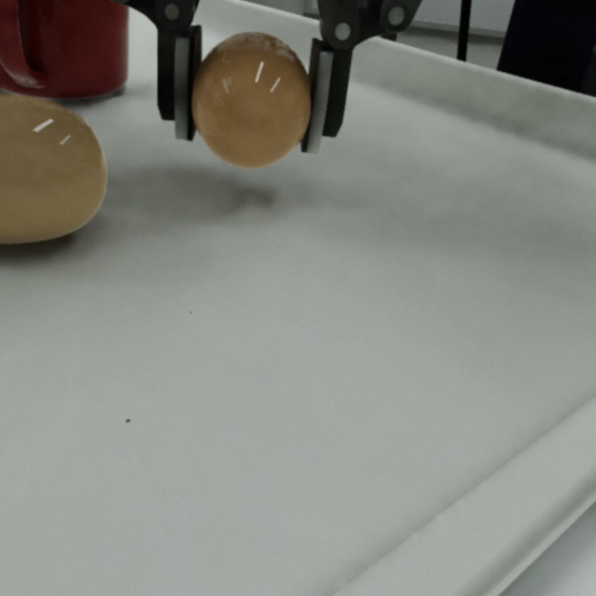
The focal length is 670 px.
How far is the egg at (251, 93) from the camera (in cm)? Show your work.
Actual span ≈ 4.8 cm
Edges: (251, 32), (251, 168)
Span in pixels = 168 − 32 = 136 px
Depth = focal length × actual span / span in pixels = 670 × 4.8 / 136 = 23.6 cm
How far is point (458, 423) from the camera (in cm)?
16.2
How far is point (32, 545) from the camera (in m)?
0.12
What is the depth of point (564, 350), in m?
0.19
